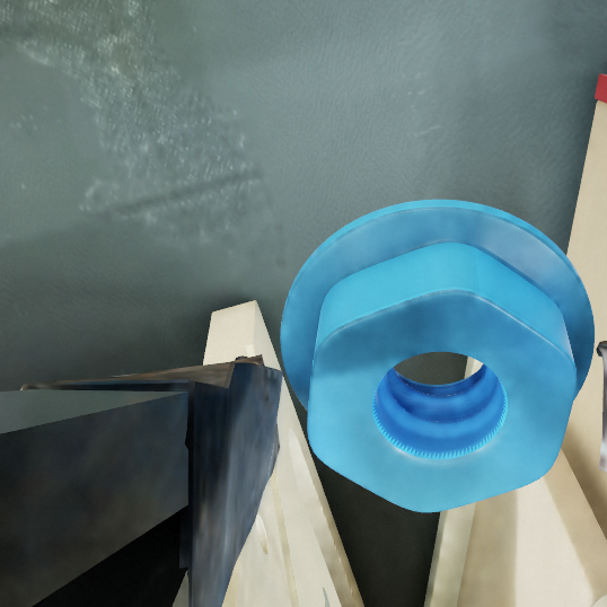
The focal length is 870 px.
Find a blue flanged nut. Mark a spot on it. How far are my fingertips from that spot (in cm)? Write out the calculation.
Where the fingertips would meet: at (435, 376), depth ≈ 10.2 cm
Blue flanged nut: at (531, 291), depth ≈ 8.9 cm
Forward = object depth - fingertip depth = 8.9 - 10.2 = -1.3 cm
Right of the fingertips ≈ 0.9 cm
Down from the fingertips ≈ -1.0 cm
Total distance = √(forward² + right² + down²) = √((-1.3)² + 0.9² + (-1.0)²) = 1.9 cm
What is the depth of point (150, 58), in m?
0.21
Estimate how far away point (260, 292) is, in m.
0.23
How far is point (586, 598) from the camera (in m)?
0.16
